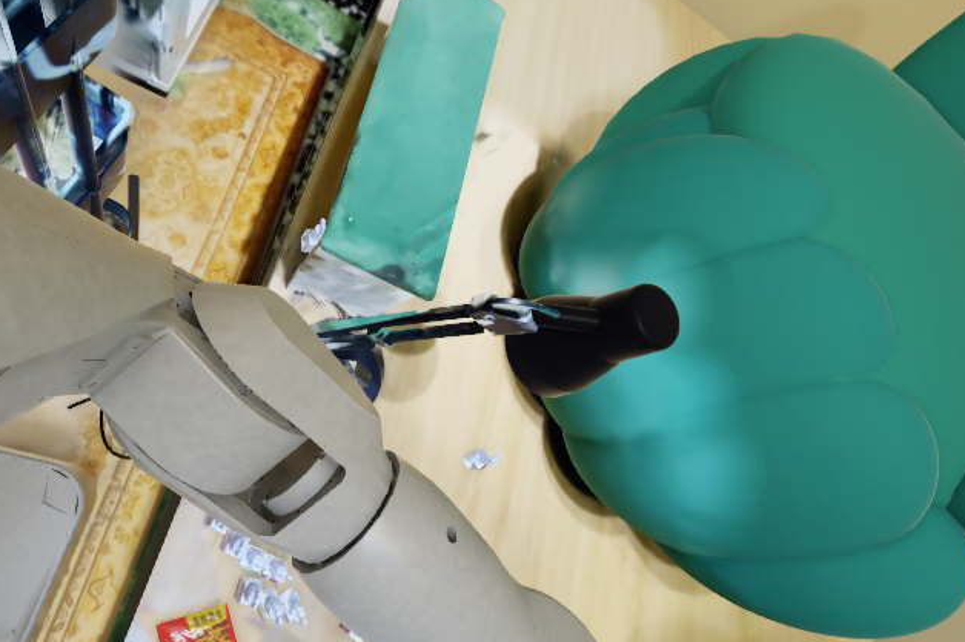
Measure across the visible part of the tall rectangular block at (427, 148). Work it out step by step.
Real span ≈ 14.8 cm
Edge pixels: (359, 122), (466, 163)
Span in the image = √((466 - 359)² + (163 - 122)²) = 115 px
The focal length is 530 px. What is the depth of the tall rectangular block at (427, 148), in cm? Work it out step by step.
Depth = focal length × real span / span in the image = 530 × 14.8 / 115 = 68.2 cm
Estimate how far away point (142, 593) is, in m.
0.624
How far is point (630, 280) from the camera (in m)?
0.637
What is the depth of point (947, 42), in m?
0.759
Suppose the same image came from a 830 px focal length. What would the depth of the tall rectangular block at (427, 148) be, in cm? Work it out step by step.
Depth = focal length × real span / span in the image = 830 × 14.8 / 115 = 106.8 cm
